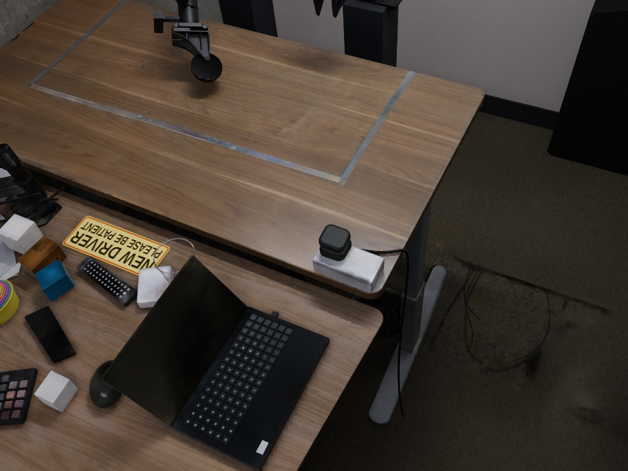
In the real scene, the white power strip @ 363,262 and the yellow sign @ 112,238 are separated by 65 centimeters, point to point.
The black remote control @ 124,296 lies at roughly 141 centimeters from the camera.
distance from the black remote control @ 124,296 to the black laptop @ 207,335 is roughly 26 centimeters
